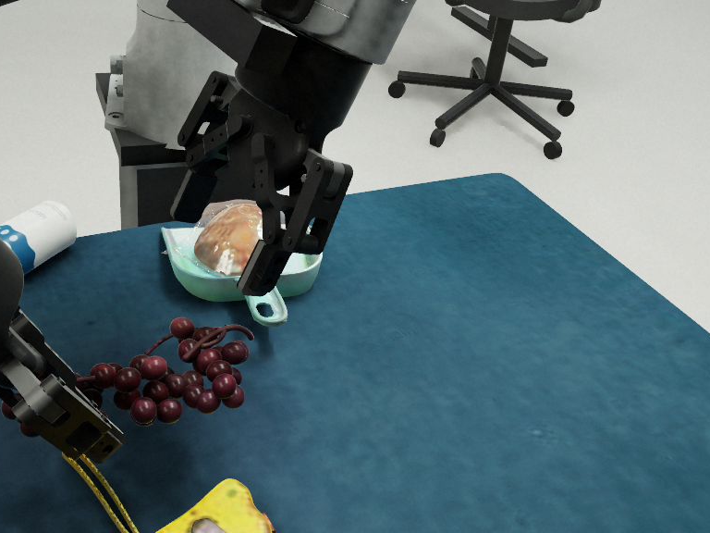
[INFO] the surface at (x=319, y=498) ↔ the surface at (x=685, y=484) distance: 281 mm
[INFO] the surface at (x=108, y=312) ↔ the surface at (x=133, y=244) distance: 107 mm
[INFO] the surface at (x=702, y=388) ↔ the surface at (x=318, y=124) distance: 446 mm
